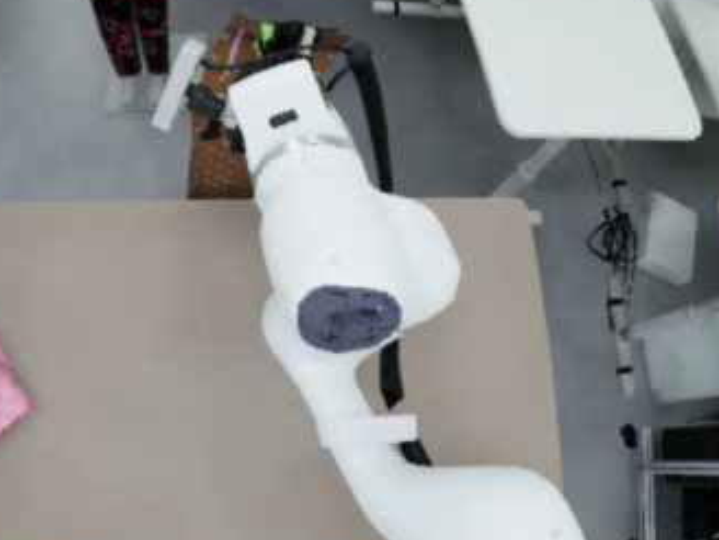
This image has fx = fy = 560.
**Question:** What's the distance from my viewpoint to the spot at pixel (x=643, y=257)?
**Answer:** roughly 2.004 metres

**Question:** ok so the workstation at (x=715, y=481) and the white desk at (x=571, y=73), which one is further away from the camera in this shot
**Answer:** the workstation

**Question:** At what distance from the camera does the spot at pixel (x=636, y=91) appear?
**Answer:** roughly 1.165 metres

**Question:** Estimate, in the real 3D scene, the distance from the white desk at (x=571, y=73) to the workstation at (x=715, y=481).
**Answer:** roughly 1.323 metres

